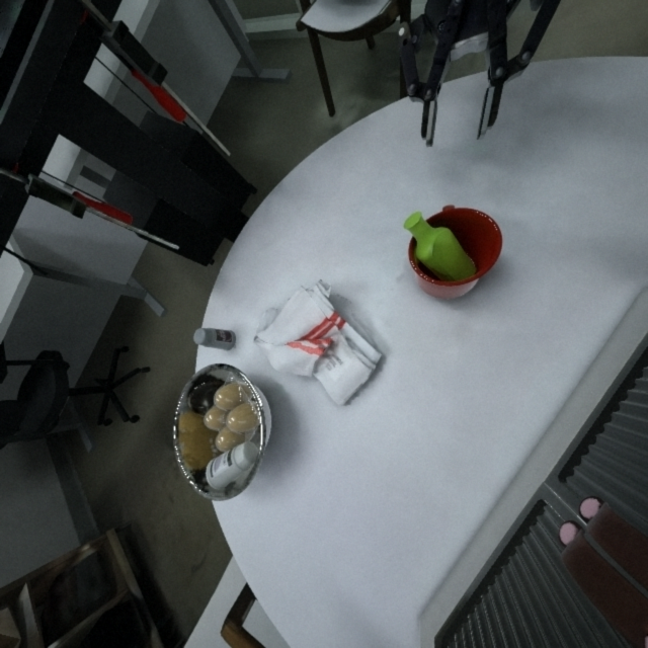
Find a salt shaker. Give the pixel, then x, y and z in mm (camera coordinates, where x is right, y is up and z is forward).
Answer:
(229, 462), at (-135, -198, 323)

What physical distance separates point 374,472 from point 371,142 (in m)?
0.552

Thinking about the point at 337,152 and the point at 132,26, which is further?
the point at 132,26

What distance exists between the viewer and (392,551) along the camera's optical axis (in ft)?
0.975

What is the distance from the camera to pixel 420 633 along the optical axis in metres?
0.255

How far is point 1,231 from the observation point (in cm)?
33.4

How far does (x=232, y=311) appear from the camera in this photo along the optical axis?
0.487 metres

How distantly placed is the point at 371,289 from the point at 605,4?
173.1 cm

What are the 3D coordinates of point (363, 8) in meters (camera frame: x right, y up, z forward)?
(0.162, 1.281, 0.917)

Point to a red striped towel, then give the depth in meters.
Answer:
[308,320], 0.355 meters

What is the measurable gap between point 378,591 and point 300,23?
5.944ft

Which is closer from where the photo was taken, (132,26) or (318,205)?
(318,205)

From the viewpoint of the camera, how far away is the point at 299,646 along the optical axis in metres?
0.325

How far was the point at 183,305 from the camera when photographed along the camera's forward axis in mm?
1705

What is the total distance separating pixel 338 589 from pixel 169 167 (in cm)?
74.4

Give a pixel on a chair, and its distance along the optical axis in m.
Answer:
(343,24), 0.930 m

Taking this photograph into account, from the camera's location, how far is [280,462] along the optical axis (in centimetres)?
38.3

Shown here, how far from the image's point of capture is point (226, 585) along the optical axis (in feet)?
2.486

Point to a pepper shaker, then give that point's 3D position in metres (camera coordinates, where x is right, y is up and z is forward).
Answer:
(227, 342), at (-0.193, -0.037, 0.450)

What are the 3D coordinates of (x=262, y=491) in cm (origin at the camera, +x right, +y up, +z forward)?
(-10.5, -28.8, 38.8)

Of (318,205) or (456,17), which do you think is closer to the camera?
(456,17)
